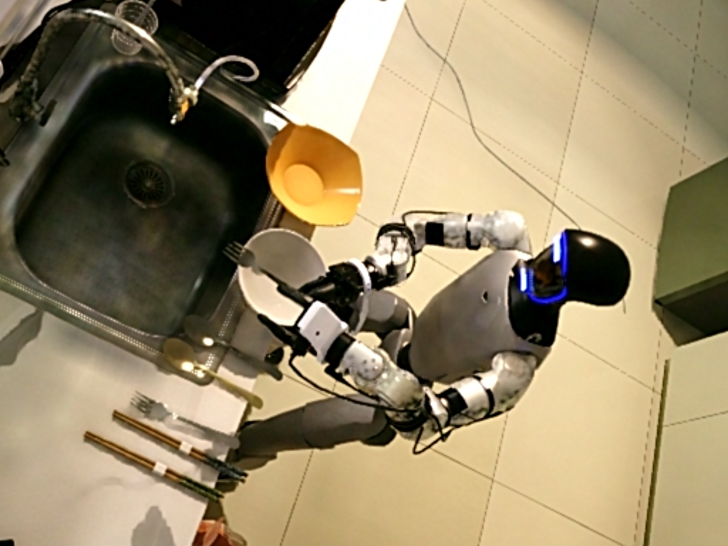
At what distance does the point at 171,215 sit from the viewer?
1.653 metres

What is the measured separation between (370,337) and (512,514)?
70.0 centimetres

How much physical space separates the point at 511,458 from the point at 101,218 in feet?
5.202

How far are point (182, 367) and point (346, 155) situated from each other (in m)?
0.511

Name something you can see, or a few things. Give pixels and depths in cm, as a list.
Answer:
- chopsticks [130,454]: 125.8 cm
- orange basin [312,157]: 158.0 cm
- silver fork [246,256]: 121.1 cm
- silver spoon [199,334]: 137.5 cm

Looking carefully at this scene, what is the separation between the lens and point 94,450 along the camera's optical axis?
1240 mm

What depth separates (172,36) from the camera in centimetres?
154.3

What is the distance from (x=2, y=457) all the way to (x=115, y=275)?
0.458 metres

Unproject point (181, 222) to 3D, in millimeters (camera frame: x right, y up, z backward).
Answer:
(-358, 99, -1657)

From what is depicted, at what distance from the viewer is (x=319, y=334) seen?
1.119m

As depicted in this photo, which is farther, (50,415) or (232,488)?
(232,488)

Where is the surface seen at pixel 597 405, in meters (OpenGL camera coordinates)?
(0.809, -0.460, -2.902)

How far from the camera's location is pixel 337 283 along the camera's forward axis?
4.271ft

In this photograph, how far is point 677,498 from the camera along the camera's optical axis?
270.1cm

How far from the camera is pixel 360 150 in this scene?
2754 millimetres

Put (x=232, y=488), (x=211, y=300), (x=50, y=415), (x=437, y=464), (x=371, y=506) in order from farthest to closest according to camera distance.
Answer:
(x=437, y=464) > (x=371, y=506) > (x=232, y=488) > (x=211, y=300) > (x=50, y=415)

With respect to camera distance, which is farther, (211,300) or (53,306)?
(211,300)

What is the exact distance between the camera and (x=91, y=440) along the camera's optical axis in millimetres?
1239
